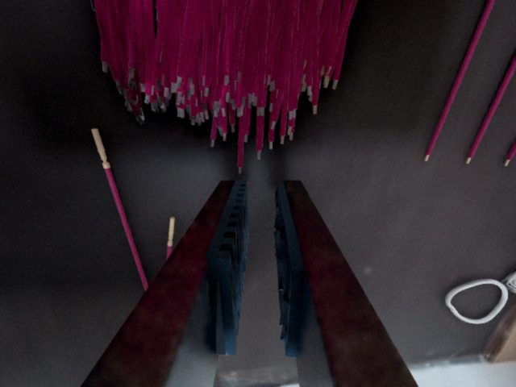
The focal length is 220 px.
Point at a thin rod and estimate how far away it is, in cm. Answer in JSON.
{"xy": [201, 50], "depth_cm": 6.8}
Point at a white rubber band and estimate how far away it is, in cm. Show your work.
Position in the image: (459, 316)
Opposite edges: (451, 310), (507, 292)
Size in the image = sqrt((507 - 451)^2 + (310 - 292)^2) = 59 px
Actual size ≈ 3.8 cm
Distance from the camera = focal length * actual size / size in the image = 220 * 3.8 / 59 = 14.2 cm
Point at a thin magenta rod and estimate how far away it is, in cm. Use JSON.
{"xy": [501, 92], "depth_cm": 9.3}
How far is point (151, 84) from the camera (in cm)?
6.7
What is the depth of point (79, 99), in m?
0.083
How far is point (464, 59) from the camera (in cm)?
8.7
